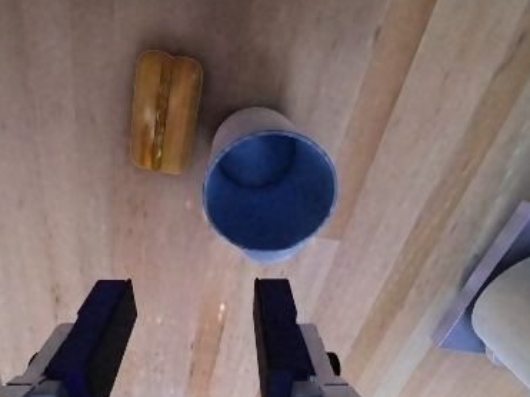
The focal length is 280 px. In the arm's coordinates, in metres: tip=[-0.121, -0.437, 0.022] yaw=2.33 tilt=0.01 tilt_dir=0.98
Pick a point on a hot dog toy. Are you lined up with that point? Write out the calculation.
Hot dog toy: pixel (170, 100)
Where the gripper would land: (206, 205)
Offset right in the picture ~ -0.030 m
Offset up in the picture ~ 0.052 m
Picture right, in the arm's axes = (cos(yaw), sin(yaw)) = (cos(2.33), sin(2.33)) = (-0.688, 0.725)
Picture up, in the arm's axes = (-sin(yaw), cos(yaw)) = (-0.725, -0.688)
Move = offset right * picture right + offset up * picture up = -0.030 * (-0.688, 0.725) + 0.052 * (-0.725, -0.688) = (-0.017, -0.058) m
Goal = tip + move = (-0.121, -0.437) + (-0.017, -0.058) = (-0.138, -0.495) m
Distance to move = sqrt((-0.017)**2 + (-0.058)**2) = 0.060 m
Lined up (within 0.02 m)? 0.060 >= 0.02, so no
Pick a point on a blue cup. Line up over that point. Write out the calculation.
Blue cup: pixel (259, 206)
Where the gripper would land: (206, 205)
Offset right in the picture ~ 0.039 m
Offset up in the picture ~ -0.032 m
Picture right, in the arm's axes = (cos(yaw), sin(yaw)) = (cos(2.33), sin(2.33)) = (-0.688, 0.725)
Picture up, in the arm's axes = (-sin(yaw), cos(yaw)) = (-0.725, -0.688)
Move = offset right * picture right + offset up * picture up = 0.039 * (-0.688, 0.725) + (-0.032) * (-0.725, -0.688) = (-0.004, 0.050) m
Goal = tip + move = (-0.121, -0.437) + (-0.004, 0.050) = (-0.125, -0.387) m
Distance to move = sqrt((-0.004)**2 + 0.050**2) = 0.050 m
Lined up to begin with (within 0.02 m)? 0.050 >= 0.02, so no
